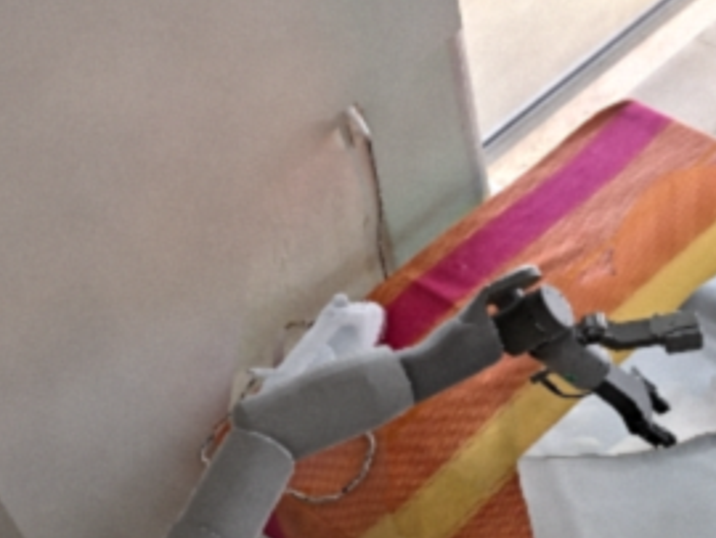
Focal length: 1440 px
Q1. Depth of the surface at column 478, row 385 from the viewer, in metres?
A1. about 1.96 m

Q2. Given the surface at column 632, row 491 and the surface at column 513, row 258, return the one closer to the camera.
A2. the surface at column 632, row 491

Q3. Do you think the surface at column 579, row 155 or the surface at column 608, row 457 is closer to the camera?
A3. the surface at column 608, row 457

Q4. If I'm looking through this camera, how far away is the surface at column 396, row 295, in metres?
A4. about 2.11 m

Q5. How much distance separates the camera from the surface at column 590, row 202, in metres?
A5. about 2.16 m

